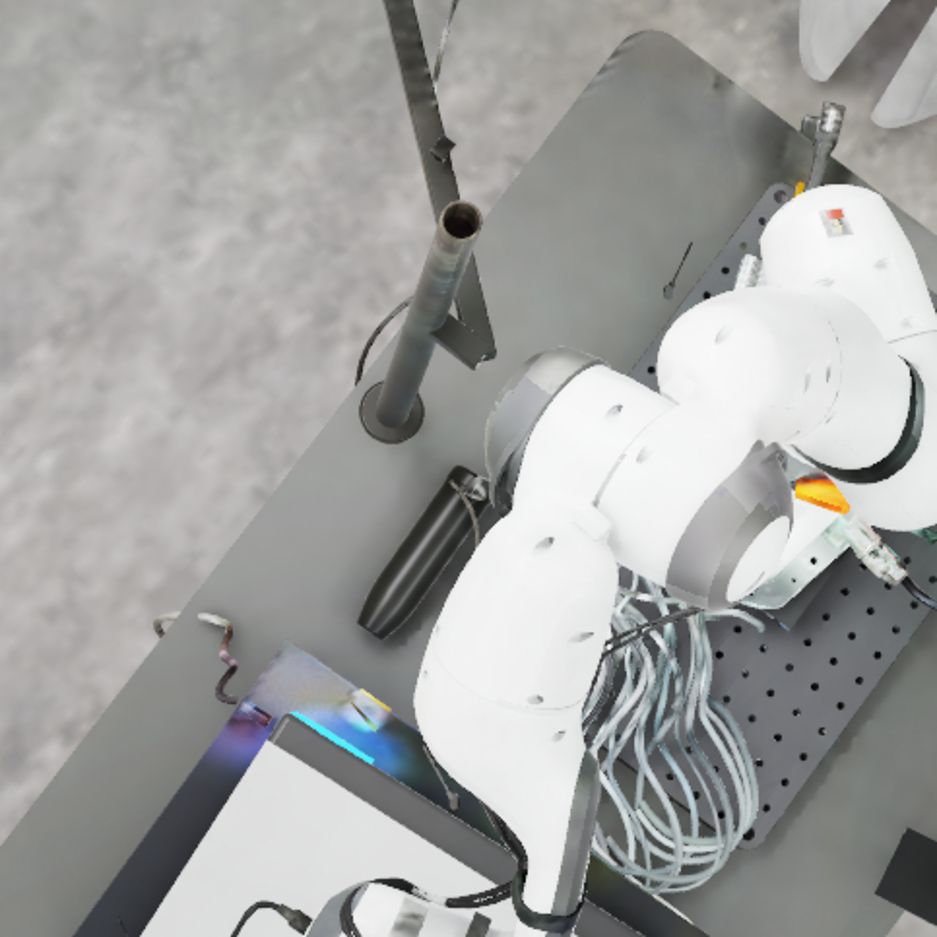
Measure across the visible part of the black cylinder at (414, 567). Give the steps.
Physical size: about 15.1 cm
Opposite edges: (369, 634), (478, 475)
Size in the image = sqrt((478 - 369)^2 + (634 - 475)^2) = 193 px
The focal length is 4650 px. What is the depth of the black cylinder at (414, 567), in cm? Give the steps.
Distance from the camera = focal length * physical size / size in the image = 4650 * 15.1 / 193 = 363.8 cm
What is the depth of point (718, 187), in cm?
374.9
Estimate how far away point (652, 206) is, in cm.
374.0
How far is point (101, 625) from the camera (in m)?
4.552
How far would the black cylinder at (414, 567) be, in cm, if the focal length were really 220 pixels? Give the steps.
Distance from the camera = focal length * physical size / size in the image = 220 * 15.1 / 193 = 17.2 cm
